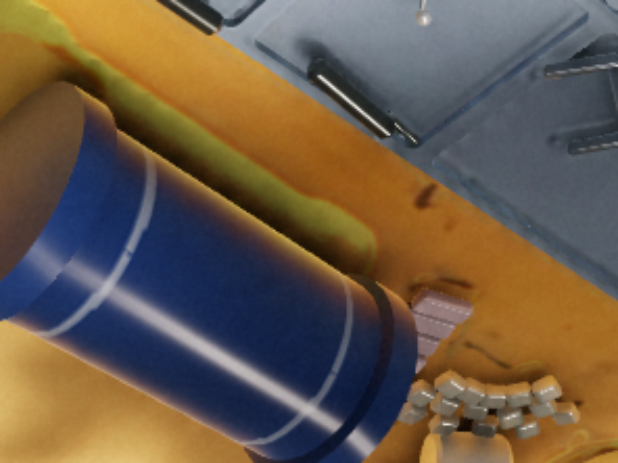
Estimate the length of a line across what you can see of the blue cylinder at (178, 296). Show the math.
Real span ≈ 3.3 cm
Edges: (131, 387), (229, 200)
Span in pixels = √((229 - 131)² + (387 - 200)²) = 211 px
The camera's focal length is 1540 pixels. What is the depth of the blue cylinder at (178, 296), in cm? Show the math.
Distance = focal length × real span / span in pixels = 1540 × 3.3 / 211 = 24.1 cm
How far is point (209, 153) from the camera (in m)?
0.252
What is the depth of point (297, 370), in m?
0.245
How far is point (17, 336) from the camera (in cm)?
29.1
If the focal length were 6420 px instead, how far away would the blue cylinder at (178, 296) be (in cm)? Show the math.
Distance = focal length × real span / span in pixels = 6420 × 3.3 / 211 = 100.4 cm
